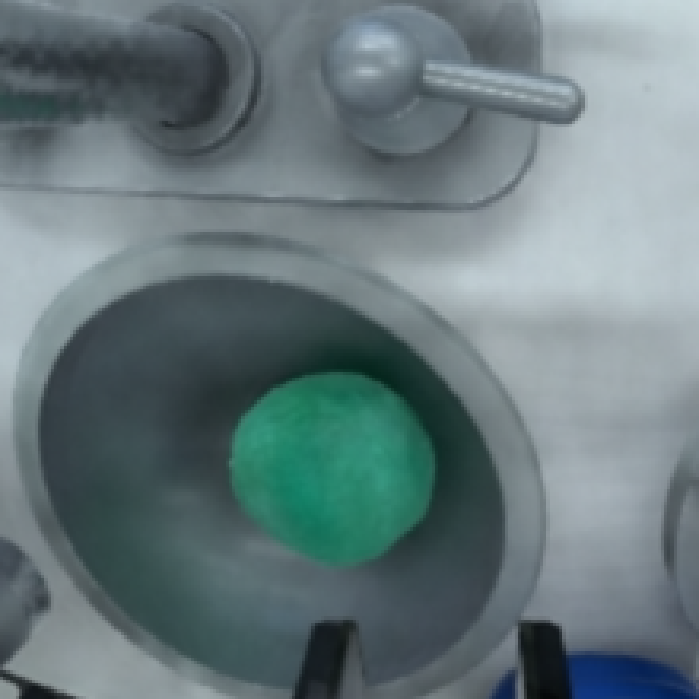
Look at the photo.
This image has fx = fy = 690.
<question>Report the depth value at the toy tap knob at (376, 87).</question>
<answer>The toy tap knob at (376, 87) lies at roughly 91 millimetres from the camera.</answer>
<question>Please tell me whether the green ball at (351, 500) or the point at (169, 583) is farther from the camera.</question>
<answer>Given the green ball at (351, 500) and the point at (169, 583), the farther one from the lens is the point at (169, 583).</answer>
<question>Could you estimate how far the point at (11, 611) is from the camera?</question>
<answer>The scene depth at the point at (11, 611) is 95 millimetres.</answer>
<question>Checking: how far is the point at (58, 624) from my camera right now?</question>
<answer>Relative to the camera, the point at (58, 624) sits at a depth of 238 millimetres.</answer>
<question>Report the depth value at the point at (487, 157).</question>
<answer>The camera is separated from the point at (487, 157) by 137 millimetres.</answer>
